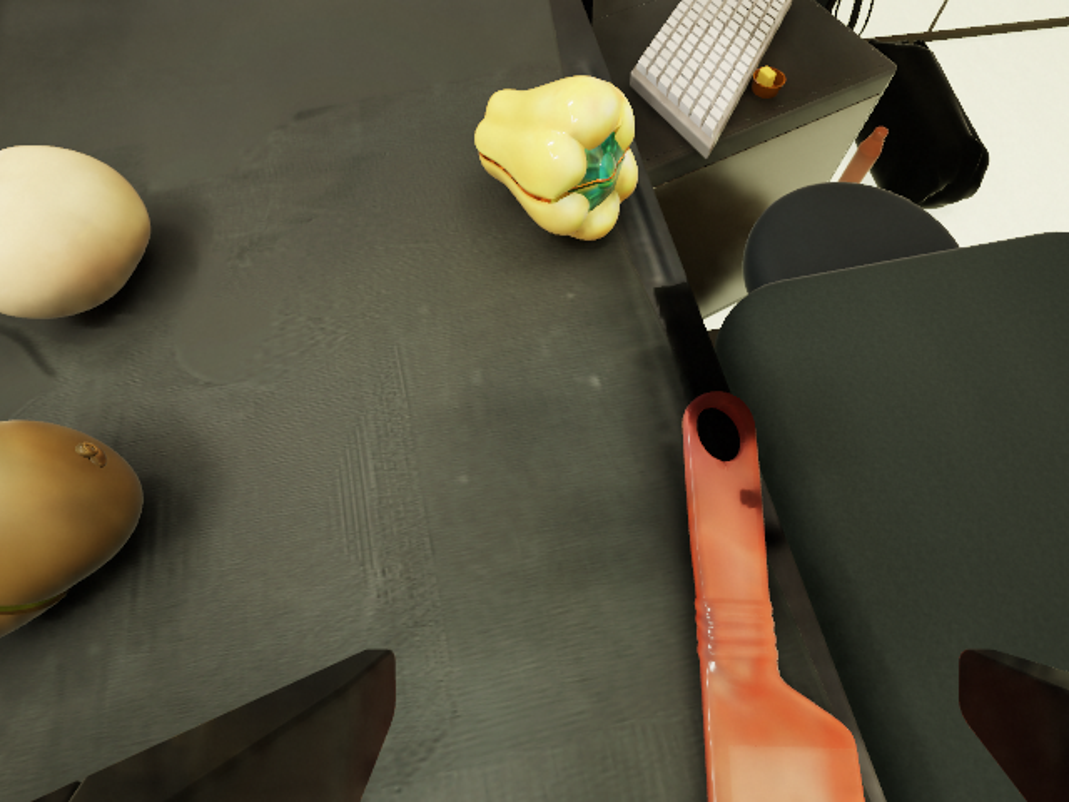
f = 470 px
How wide is the yellow toy pepper near (567, 124) where the fingers would close on it (centimetres)? Leave out the unit.
3.4

Estimate the true distance between the keyboard near (735, 35) and the toy egg near (77, 234). Give it in centimetres. Leave out the unit.
74.7

Which lies at a shorter distance from the camera: the red toy knife or the yellow toy pepper near (567, 124)?
red toy knife

what is distance of the keyboard to the camera
Give it in centimetres. Leave out the unit.
63.2

Figure out the length of the yellow toy pepper near (567, 124). Give it in centimetres. Leave out the unit.
5.8

